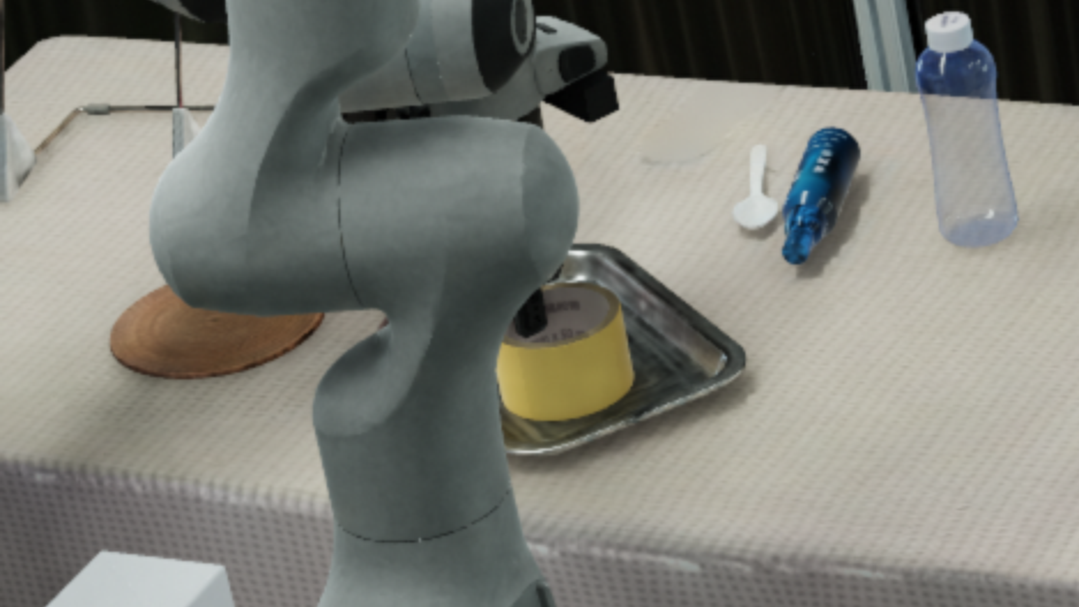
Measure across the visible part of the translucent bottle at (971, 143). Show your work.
True span: about 5.1 cm
Endpoints: (929, 150), (1002, 139)
Span in the image = sqrt((1002 - 929)^2 + (150 - 139)^2) = 74 px
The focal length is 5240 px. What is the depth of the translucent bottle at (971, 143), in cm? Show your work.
Distance from the camera = focal length * true span / span in the image = 5240 * 5.1 / 74 = 361.1 cm
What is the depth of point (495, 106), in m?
3.467
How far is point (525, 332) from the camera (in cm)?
357.7
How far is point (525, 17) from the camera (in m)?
3.397
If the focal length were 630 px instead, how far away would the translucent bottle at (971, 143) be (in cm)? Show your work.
Distance from the camera = focal length * true span / span in the image = 630 * 5.1 / 74 = 43.4 cm
